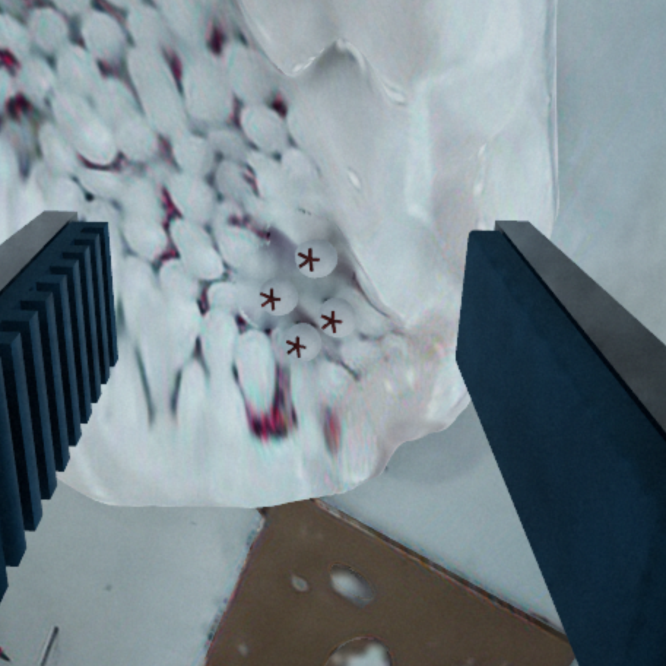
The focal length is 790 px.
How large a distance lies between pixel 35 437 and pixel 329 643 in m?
0.343

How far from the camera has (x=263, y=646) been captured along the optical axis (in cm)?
38.8

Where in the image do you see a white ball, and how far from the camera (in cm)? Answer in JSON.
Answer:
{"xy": [333, 308], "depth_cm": 28.1}

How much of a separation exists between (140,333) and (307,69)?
0.113 metres

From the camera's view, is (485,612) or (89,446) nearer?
(89,446)

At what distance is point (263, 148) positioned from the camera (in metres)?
0.264

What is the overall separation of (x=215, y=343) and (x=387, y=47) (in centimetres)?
13.5

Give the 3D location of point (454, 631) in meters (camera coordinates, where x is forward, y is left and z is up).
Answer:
(0.353, -0.053, -0.131)

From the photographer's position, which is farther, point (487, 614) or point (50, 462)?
point (487, 614)

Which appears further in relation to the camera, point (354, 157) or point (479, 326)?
point (354, 157)

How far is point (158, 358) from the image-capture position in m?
0.285

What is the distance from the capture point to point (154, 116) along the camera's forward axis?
0.892ft

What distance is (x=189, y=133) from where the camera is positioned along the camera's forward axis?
0.269 metres

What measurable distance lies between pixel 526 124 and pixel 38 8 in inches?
6.68

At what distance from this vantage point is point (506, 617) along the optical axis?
0.344m

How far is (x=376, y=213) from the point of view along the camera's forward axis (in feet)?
0.787

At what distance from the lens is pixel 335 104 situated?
0.240m

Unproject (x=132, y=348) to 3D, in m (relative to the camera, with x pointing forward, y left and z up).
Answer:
(0.282, 0.072, -0.005)
